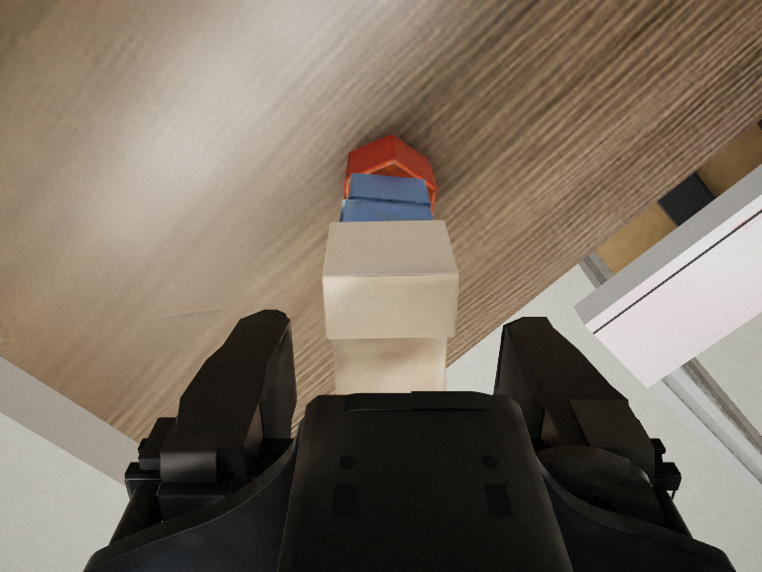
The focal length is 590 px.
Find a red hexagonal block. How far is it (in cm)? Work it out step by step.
Pixel: (382, 162)
Edges: (347, 163), (434, 178)
Apparent span = √((434 - 347)² + (178 - 163)²) = 88 px
True span ≈ 3.7 cm
Depth = focal length · true span / apparent span = 590 · 3.7 / 88 = 24.8 cm
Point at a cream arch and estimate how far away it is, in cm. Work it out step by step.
Pixel: (395, 314)
Edges: (324, 308), (457, 305)
Apparent span = √((457 - 324)² + (308 - 305)²) = 133 px
True span ≈ 2.8 cm
Depth = focal length · true span / apparent span = 590 · 2.8 / 133 = 12.4 cm
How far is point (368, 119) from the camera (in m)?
0.26
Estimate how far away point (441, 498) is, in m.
0.06
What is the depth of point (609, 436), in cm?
10.1
